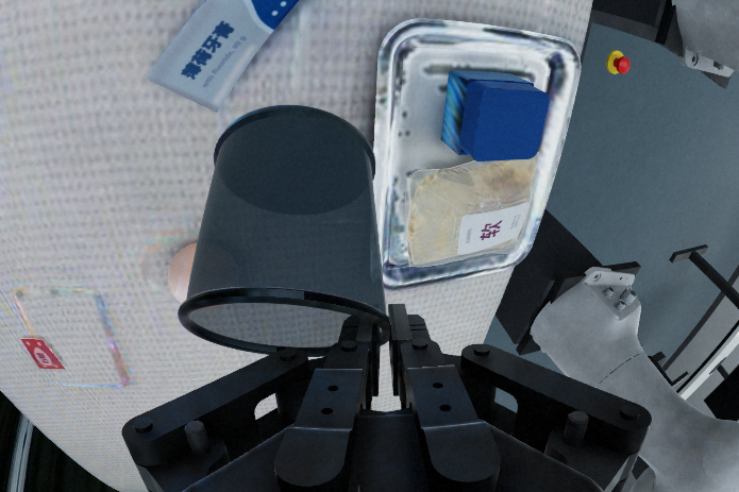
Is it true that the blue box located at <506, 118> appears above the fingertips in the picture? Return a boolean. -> true
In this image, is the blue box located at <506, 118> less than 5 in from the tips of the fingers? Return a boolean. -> false
